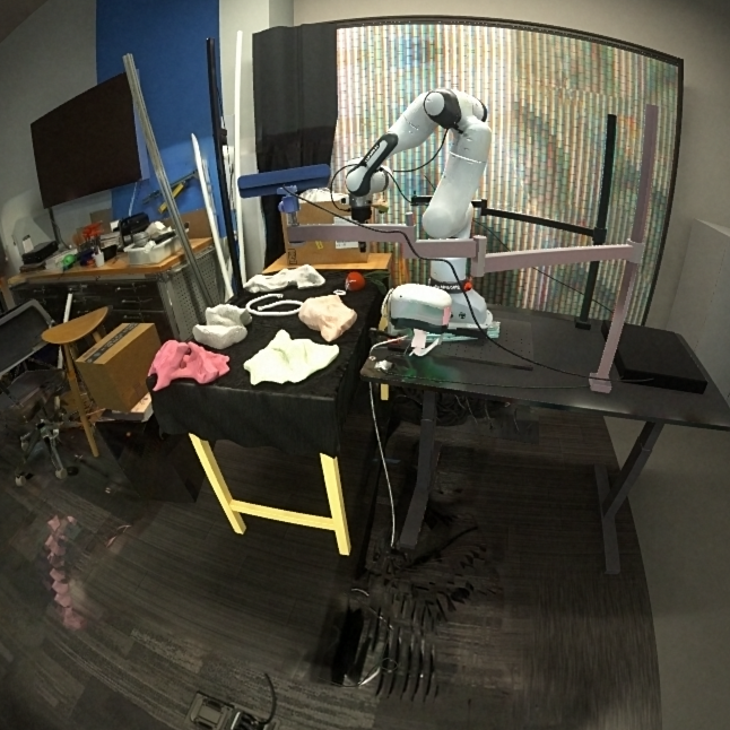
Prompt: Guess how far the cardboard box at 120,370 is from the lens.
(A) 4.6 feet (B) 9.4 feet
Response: A

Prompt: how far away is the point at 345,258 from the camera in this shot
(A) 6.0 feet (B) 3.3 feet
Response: A

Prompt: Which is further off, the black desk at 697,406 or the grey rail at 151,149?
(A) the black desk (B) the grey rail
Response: B

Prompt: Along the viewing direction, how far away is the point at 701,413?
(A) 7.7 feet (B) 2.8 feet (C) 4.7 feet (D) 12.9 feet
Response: B

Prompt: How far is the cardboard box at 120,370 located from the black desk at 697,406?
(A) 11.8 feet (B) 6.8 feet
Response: B

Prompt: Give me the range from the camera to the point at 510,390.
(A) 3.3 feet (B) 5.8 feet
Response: A

